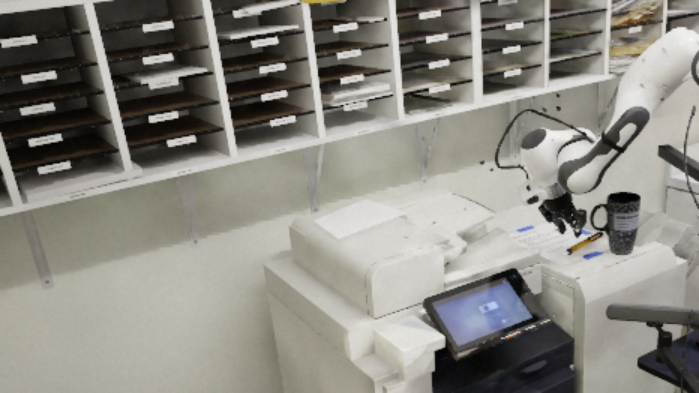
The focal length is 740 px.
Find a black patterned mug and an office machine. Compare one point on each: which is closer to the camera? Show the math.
Black patterned mug: at (627, 209), depth: about 195.3 cm
Office machine: at (387, 284), depth: about 175.8 cm
Depths: 175.8 < 195.3
Closer: office machine
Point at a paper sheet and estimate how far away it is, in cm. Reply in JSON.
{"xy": [374, 216], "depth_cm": 205.5}
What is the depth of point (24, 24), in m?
1.759
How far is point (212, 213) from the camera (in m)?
2.149
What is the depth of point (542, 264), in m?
2.022
